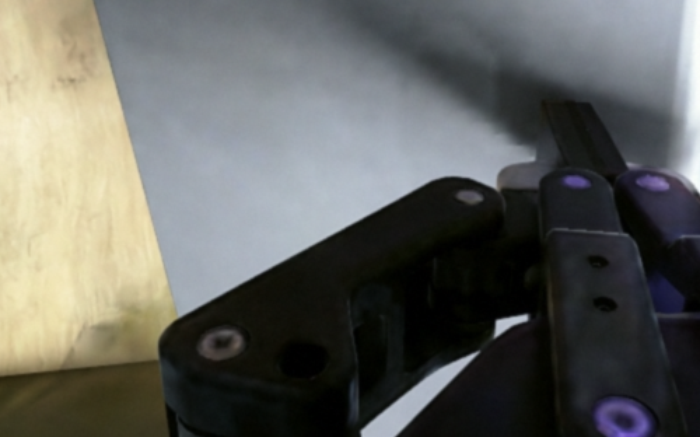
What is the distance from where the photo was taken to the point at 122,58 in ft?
1.088

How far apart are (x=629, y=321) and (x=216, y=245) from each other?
27.6cm

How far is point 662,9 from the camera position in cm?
14.0

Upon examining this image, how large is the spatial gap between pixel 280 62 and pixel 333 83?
0.025 metres

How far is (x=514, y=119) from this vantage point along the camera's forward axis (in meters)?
0.182

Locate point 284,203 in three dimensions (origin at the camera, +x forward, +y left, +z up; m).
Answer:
(0.284, 0.023, 0.006)

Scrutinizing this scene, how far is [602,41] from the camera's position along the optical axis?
0.153m

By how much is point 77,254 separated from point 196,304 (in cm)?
42.5

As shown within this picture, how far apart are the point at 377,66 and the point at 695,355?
0.451 feet

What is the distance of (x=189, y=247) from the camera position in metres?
0.370

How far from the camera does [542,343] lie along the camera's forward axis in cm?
9.3

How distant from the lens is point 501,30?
0.563 feet

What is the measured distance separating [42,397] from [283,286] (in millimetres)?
728

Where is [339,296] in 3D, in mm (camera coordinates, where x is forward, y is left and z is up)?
(98, 1, -9)

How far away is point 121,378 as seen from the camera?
83.0cm

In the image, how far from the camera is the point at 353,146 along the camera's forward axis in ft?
0.774

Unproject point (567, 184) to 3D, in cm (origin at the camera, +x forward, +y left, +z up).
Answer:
(12.2, -3.6, 0.6)

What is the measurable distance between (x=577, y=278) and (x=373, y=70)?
0.430ft
